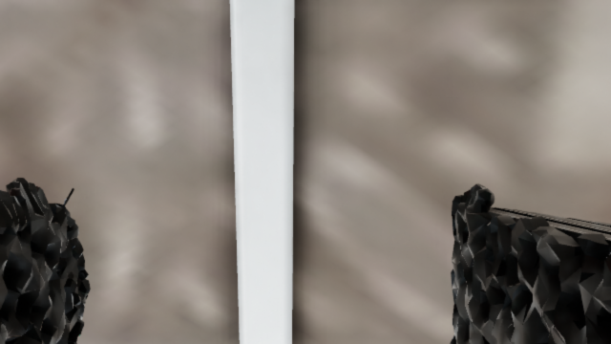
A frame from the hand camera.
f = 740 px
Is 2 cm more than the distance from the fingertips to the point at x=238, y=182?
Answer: No.
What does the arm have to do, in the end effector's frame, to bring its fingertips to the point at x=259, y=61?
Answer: 0.2 cm to the left, then 1.5 cm up, then 3.7 cm forward.
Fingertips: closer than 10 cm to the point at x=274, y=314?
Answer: Yes.
